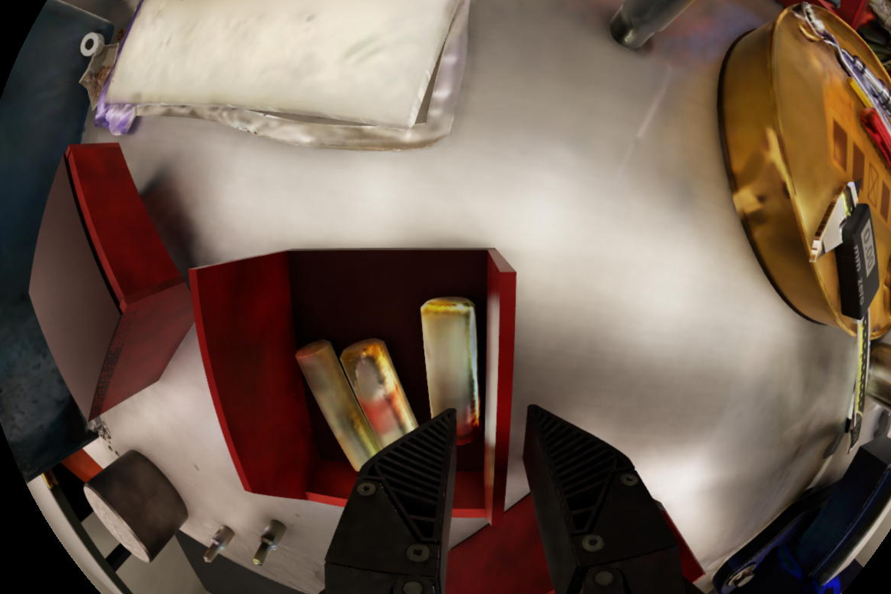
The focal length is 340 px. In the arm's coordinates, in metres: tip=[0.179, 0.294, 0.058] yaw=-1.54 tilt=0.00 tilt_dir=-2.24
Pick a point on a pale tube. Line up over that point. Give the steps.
Pale tube: at (453, 356)
Spot straight below the gripper: (487, 395)
Gap right in the image ≈ -0.014 m
Gap up in the image ≈ 0.029 m
Image right, in the arm's axes = (cos(yaw), sin(yaw)) = (cos(-1.54), sin(-1.54)) = (0.031, -1.000)
Image up, in the arm's axes = (-sin(yaw), cos(yaw)) = (1.000, 0.031)
Move = gap right × image right + gap up × image up = -0.014 × (0.031, -1.000) + 0.029 × (1.000, 0.031) = (0.029, 0.015) m
New position = tip + move = (0.179, 0.294) + (0.029, 0.015) = (0.208, 0.309) m
Length of the move = √(0.029² + 0.015²) = 0.033 m
Already lined up (within 0.02 m)? 0.033 ≥ 0.02, so no
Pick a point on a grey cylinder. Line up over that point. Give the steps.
Grey cylinder: at (163, 490)
Spot straight below the gripper: (487, 395)
Gap right in the image ≈ -0.284 m
Gap up in the image ≈ -0.142 m
Image right, in the arm's axes = (cos(yaw), sin(yaw)) = (cos(-1.54), sin(-1.54)) = (0.031, -1.000)
Image up, in the arm's axes = (-sin(yaw), cos(yaw)) = (1.000, 0.031)
Move = gap right × image right + gap up × image up = -0.284 × (0.031, -1.000) + (-0.142) × (1.000, 0.031) = (-0.151, 0.280) m
New position = tip + move = (0.179, 0.294) + (-0.151, 0.280) = (0.028, 0.574) m
Length of the move = √((-0.151)² + 0.280²) = 0.318 m
Already lined up (within 0.02 m)? 0.318 ≥ 0.02, so no
